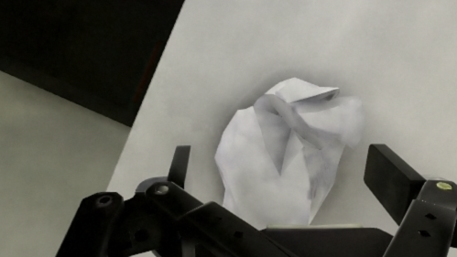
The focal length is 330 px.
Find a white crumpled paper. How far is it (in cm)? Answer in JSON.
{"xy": [301, 138], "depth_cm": 16.5}
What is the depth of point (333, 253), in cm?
8.9
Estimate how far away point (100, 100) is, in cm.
106.1
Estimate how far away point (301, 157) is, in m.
0.15
